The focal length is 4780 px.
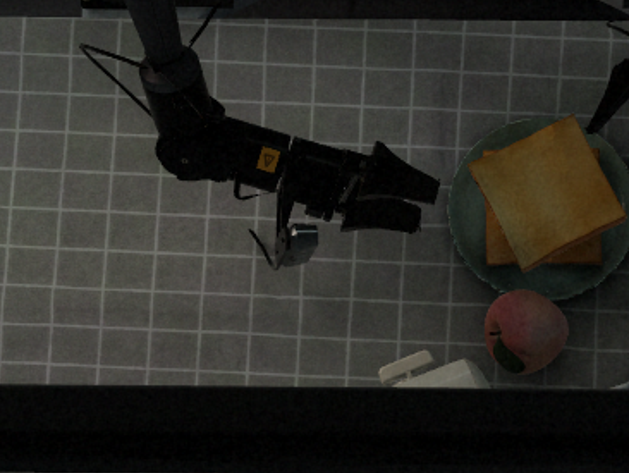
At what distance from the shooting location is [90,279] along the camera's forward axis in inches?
182.87

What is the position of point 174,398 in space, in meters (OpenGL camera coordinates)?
(-0.084, -0.097, -2.873)

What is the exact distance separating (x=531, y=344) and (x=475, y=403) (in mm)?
1681

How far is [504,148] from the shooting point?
456.0 centimetres

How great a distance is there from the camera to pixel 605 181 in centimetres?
455.3

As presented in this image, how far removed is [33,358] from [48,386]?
1.75m

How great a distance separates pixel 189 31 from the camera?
4.71m

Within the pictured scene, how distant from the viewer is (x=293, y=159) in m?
4.46

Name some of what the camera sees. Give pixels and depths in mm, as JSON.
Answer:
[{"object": "pink peach", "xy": [531, 324], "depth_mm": 4539}]

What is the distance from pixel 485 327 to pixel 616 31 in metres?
0.34

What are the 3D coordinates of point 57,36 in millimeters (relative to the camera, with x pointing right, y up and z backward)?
(-252, 196, -4711)

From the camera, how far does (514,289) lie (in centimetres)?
462.4

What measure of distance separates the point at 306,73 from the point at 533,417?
185.6 centimetres

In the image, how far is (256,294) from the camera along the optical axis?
4635mm

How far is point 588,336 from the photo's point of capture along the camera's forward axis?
461.2 centimetres
